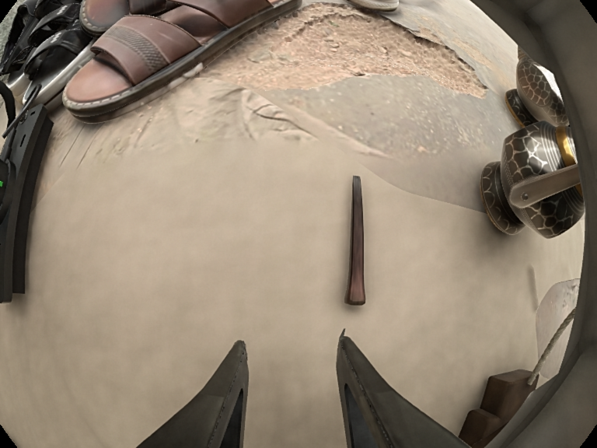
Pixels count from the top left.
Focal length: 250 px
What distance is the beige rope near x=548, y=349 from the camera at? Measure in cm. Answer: Maybe 11.2 centimetres.
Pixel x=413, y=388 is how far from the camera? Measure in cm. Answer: The depth is 14.2 centimetres.
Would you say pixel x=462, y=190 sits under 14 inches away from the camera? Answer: Yes.
